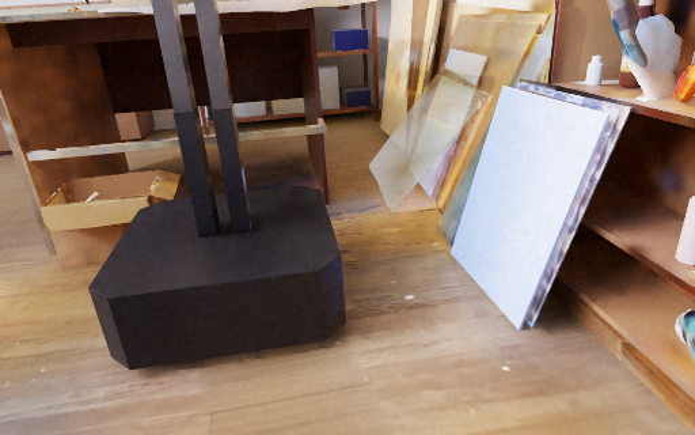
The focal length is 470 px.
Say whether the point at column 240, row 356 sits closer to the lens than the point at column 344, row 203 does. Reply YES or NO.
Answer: YES
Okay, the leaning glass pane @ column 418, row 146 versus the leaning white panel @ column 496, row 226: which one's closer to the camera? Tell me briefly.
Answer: Looks like the leaning white panel.
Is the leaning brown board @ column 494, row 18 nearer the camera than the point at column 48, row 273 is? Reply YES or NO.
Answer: NO
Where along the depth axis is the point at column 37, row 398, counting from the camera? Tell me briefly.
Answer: About 1.10 m.
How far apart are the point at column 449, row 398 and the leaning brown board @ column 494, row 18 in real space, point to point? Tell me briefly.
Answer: Just about 1.59 m.
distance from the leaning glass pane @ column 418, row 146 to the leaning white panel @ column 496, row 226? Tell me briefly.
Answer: About 0.81 m apart.
